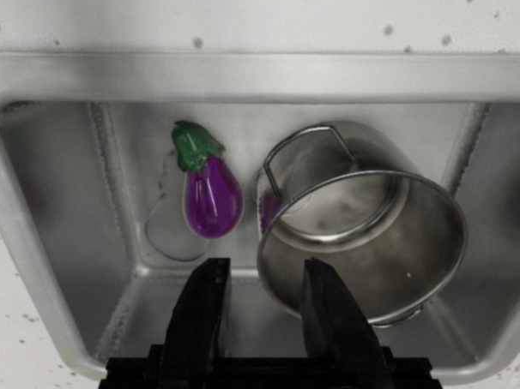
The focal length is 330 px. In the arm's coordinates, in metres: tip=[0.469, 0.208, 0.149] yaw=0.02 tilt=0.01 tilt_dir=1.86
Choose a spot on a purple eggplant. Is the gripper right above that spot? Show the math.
Purple eggplant: pixel (205, 182)
Spot straight below the gripper: (259, 187)
Gap right in the image ~ -0.031 m
Gap up in the image ~ 0.011 m
Image right, in the arm's axes = (cos(yaw), sin(yaw)) = (cos(0.02), sin(0.02)) = (1.000, 0.020)
Image up, in the arm's axes = (-sin(yaw), cos(yaw)) = (-0.020, 1.000)
Move = gap right * image right + gap up * image up = -0.031 * (1.000, 0.020) + 0.011 * (-0.020, 1.000) = (-0.031, 0.010) m
Target = tip + move = (0.469, 0.208) + (-0.031, 0.010) = (0.438, 0.218) m
Distance to move = sqrt((-0.031)**2 + 0.010**2) = 0.033 m
Lined up (within 0.02 m)? 0.033 >= 0.02, so no
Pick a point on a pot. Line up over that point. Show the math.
Pot: pixel (353, 181)
Spot straight below the gripper: (259, 187)
Gap right in the image ~ 0.058 m
Gap up in the image ~ 0.002 m
Image right, in the arm's axes = (cos(yaw), sin(yaw)) = (cos(0.02), sin(0.02)) = (1.000, 0.020)
Image up, in the arm's axes = (-sin(yaw), cos(yaw)) = (-0.020, 1.000)
Move = gap right * image right + gap up * image up = 0.058 * (1.000, 0.020) + 0.002 * (-0.020, 1.000) = (0.058, 0.003) m
Target = tip + move = (0.469, 0.208) + (0.058, 0.003) = (0.527, 0.211) m
Distance to move = sqrt(0.058**2 + 0.003**2) = 0.058 m
Lined up before the move (within 0.02 m)? 0.058 >= 0.02, so no
